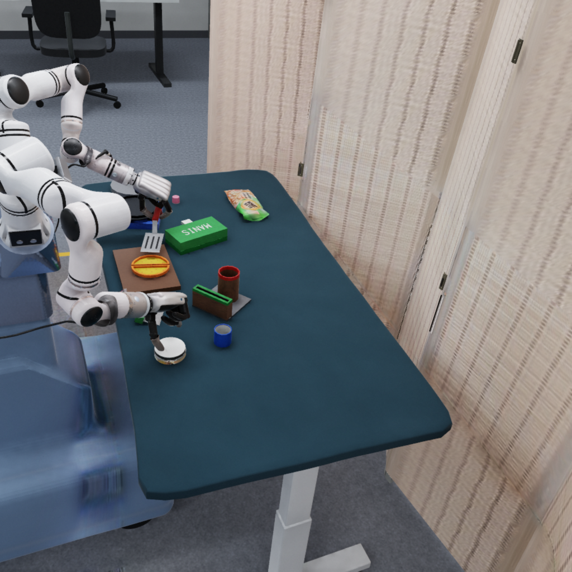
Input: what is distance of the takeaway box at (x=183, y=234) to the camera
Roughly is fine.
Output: 1.9 m.
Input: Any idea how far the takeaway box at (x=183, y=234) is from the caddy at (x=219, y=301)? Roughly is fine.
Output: 0.4 m.
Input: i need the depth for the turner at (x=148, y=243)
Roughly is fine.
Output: 1.8 m.
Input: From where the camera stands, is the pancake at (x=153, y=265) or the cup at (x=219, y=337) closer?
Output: The cup.
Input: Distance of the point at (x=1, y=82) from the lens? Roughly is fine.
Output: 1.5 m.
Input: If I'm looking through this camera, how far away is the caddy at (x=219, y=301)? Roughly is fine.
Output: 1.6 m.
